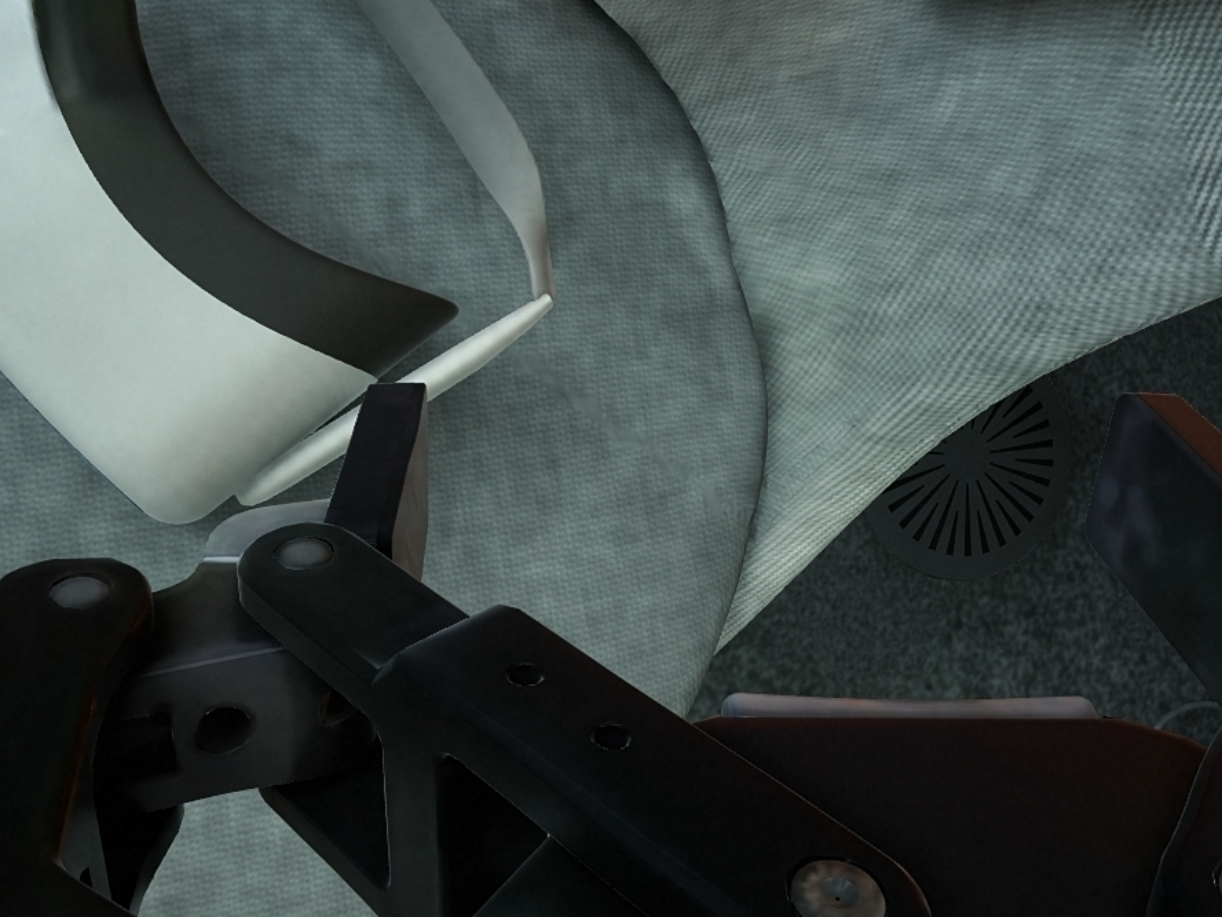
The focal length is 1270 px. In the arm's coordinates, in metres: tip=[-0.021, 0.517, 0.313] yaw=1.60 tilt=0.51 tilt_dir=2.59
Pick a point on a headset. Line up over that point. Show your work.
Headset: at (65, 211)
Where the gripper would land: (402, 389)
Error right in the image ≈ -0.097 m
Error up in the image ≈ 0.049 m
Image right, in the arm's axes = (cos(yaw), sin(yaw)) = (cos(1.60), sin(1.60)) = (-0.029, 1.000)
Image up, in the arm's axes = (-sin(yaw), cos(yaw)) = (-1.000, -0.029)
Move = error right · image right + error up · image up = -0.097 · (-0.029, 1.000) + 0.049 · (-1.000, -0.029) = (-0.046, -0.098) m
Target = tip + move = (-0.021, 0.517) + (-0.046, -0.098) = (-0.067, 0.419) m
Distance to move = √((-0.046)² + (-0.098)²) = 0.108 m
Lined up before moving (within 0.02 m)? 0.108 ≥ 0.02, so no
